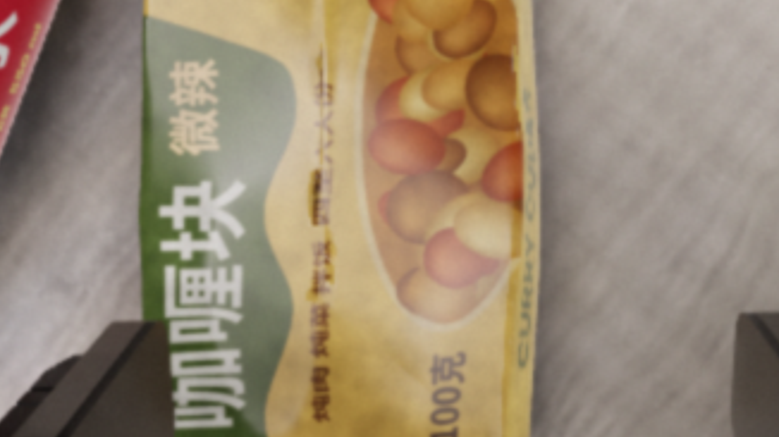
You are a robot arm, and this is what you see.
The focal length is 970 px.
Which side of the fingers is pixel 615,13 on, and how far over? The left-right offset of pixel 615,13 with respect to the end effector is 3.5 cm right.
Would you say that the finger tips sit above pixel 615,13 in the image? No.
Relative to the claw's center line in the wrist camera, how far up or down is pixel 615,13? In the gripper frame, the vertical correction needed to align with pixel 615,13 is 4.8 cm up.
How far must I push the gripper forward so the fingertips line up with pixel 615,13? Counting only the direction the gripper points, pixel 615,13 is ahead of the jaw tips by 7.0 cm.
